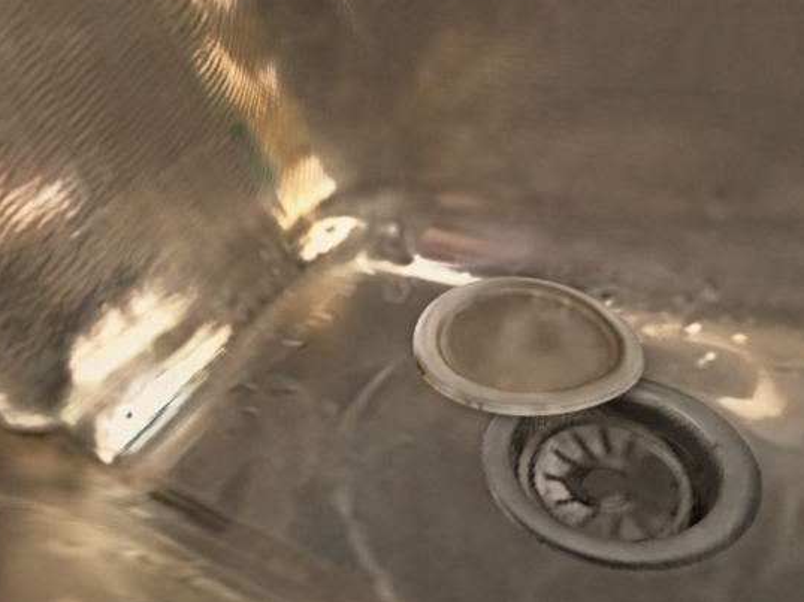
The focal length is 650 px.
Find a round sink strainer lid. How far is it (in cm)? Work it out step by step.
Position in the image: (547, 359)
Edge pixels: (413, 345), (640, 345)
Size in the image = 640 - 413 = 227 px
Real size ≈ 9.7 cm
Distance = focal length × real size / size in the image = 650 × 9.7 / 227 = 27.8 cm
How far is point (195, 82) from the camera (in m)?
0.298
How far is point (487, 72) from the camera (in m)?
0.314
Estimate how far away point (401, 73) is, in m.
0.335
